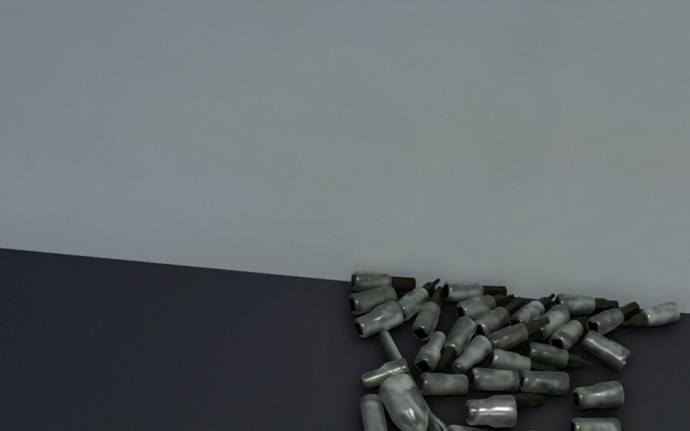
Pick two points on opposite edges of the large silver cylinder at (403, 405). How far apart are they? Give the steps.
True span ≈ 1.8 cm
Edges: (388, 414), (421, 396)
Span in pixels = √((421 - 388)² + (414 - 396)²) = 38 px
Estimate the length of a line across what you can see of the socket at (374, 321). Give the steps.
True span ≈ 2.6 cm
Edges: (355, 330), (401, 310)
Span in pixels = √((401 - 355)² + (330 - 310)²) = 50 px
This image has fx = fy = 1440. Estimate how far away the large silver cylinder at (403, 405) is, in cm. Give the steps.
Depth = focal length × true span / span in pixels = 1440 × 1.8 / 38 = 68.2 cm
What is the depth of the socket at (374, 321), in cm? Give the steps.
Depth = focal length × true span / span in pixels = 1440 × 2.6 / 50 = 74.9 cm
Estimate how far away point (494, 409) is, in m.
0.707
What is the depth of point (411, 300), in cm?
75.1
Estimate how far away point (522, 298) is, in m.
0.768
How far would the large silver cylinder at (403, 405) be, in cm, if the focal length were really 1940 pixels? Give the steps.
Depth = focal length × true span / span in pixels = 1940 × 1.8 / 38 = 91.9 cm
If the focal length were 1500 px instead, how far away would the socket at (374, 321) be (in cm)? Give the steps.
Depth = focal length × true span / span in pixels = 1500 × 2.6 / 50 = 78.0 cm
